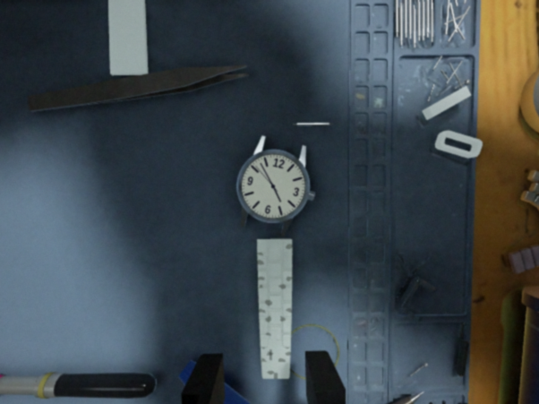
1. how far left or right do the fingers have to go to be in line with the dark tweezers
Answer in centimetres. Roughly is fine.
6 to the left
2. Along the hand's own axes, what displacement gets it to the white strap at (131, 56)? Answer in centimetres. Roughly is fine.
7 to the left, 13 up, 5 forward
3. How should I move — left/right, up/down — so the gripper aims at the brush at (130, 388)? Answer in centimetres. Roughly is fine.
7 to the left, 3 down
